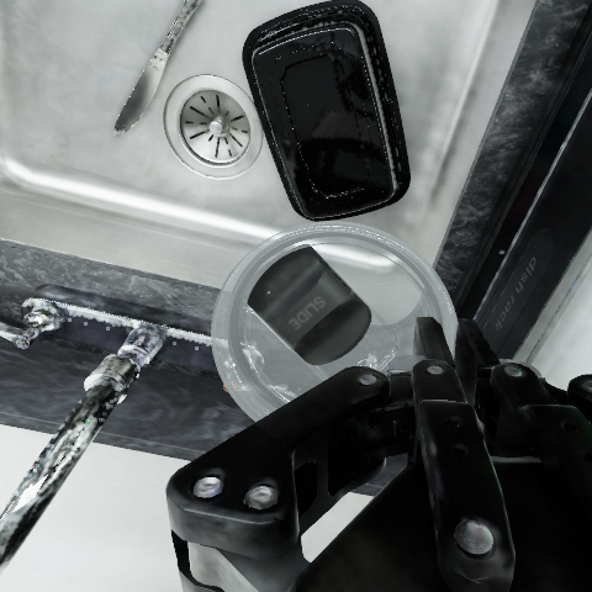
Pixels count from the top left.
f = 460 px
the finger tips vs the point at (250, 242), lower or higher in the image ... lower
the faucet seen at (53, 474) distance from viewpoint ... 225 millimeters
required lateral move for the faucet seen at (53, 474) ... left
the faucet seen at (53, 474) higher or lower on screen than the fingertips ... lower
